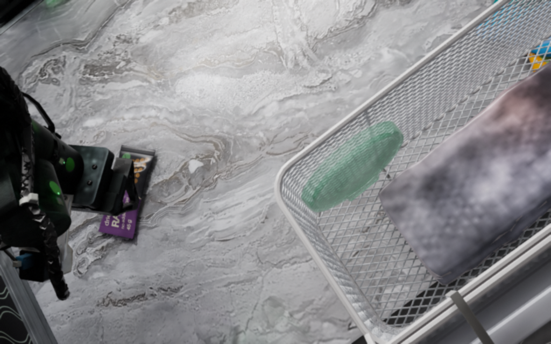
(1) distance camera the spot at pixel (306,126)
Solution: around 0.696 metres
(2) What distance separates the spot at pixel (120,12) from the camera?
Solution: around 0.809 metres
(3) Camera-to-white mesh basket at (312,240) range?
Solution: around 0.284 metres
(4) Which has more distance from the camera: the spot at pixel (543,101) or the spot at pixel (276,282)?
Solution: the spot at pixel (276,282)
(5) The white mesh basket at (312,240) from the spot at pixel (120,12), distance?
Solution: around 0.648 metres
(6) I want to know how far the spot at pixel (54,176) is from the camera.
Solution: around 0.475 metres
